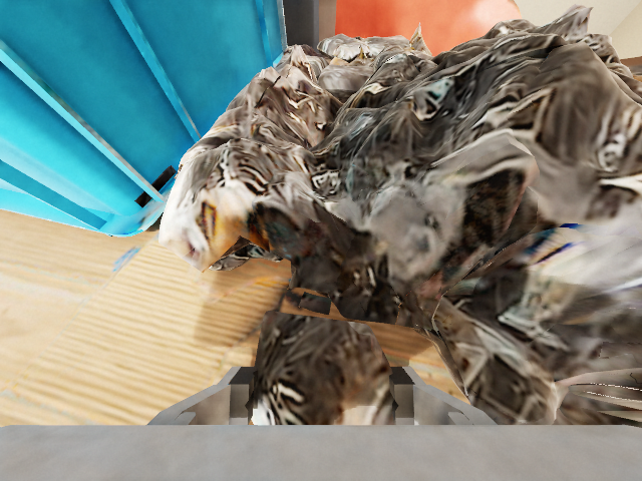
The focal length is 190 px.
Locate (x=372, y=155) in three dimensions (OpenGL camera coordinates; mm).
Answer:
(29, 47, -104)

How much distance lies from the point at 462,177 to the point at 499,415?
108 millimetres

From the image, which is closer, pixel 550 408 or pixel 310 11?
pixel 550 408

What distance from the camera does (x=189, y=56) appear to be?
0.553ft

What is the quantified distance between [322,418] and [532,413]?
0.302 ft

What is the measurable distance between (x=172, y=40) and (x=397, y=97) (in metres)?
0.19

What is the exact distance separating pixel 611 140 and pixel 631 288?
0.187ft

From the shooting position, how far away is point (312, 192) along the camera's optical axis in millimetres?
117

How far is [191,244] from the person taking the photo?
108 millimetres

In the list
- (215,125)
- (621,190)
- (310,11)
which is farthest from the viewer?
(310,11)

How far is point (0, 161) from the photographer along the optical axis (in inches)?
3.90

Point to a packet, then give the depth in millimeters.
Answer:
(370, 298), 110 millimeters

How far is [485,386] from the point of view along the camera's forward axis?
0.09m

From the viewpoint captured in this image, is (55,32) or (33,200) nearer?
(55,32)

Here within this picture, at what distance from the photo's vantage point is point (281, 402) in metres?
0.08

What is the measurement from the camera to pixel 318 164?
0.428ft

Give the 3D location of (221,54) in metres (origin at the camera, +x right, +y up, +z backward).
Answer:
(-0.108, 0.202, -0.203)

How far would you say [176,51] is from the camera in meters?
0.16
